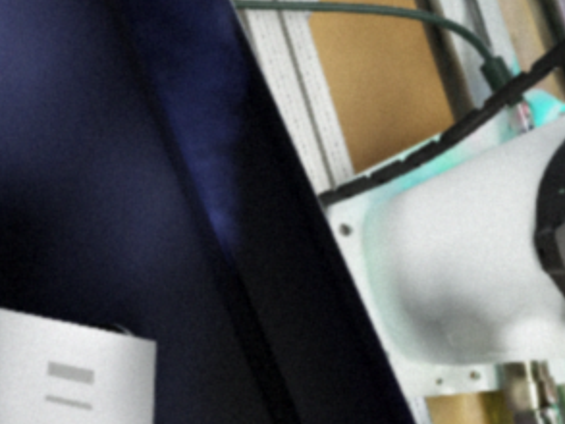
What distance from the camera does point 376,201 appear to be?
49.8cm

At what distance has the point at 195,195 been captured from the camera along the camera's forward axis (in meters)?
0.322

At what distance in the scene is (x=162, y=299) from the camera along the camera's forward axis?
1.073 ft

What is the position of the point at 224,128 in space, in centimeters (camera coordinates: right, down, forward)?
(-2.3, -3.3, 32.1)

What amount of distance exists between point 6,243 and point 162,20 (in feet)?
0.366

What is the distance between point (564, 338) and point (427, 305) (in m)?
0.069

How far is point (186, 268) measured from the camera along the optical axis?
0.331 meters

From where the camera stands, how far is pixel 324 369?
30.8 cm

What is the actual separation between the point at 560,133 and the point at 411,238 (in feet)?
0.302

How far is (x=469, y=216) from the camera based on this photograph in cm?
42.8

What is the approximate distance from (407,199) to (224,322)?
16.1 centimetres

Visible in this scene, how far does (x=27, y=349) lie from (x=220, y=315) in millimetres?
87

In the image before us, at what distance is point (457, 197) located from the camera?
0.434 m

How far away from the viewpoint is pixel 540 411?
450 millimetres

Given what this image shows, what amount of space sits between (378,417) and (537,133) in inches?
8.03

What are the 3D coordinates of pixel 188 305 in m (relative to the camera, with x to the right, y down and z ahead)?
(-0.039, 0.038, 0.328)

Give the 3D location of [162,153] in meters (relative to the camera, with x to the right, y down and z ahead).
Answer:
(-0.051, -0.025, 0.338)

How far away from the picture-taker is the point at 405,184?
503 millimetres
